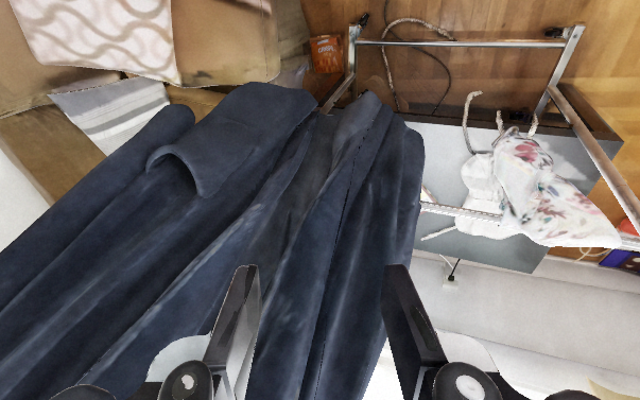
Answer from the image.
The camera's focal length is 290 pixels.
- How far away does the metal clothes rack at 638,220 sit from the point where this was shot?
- 50.5 cm.
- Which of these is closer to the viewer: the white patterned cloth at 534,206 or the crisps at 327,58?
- The white patterned cloth.
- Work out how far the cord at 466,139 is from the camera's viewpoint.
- 84.9 cm.
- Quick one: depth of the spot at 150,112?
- 108.9 cm.
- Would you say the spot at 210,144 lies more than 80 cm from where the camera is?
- No.
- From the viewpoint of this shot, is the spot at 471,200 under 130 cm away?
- Yes.
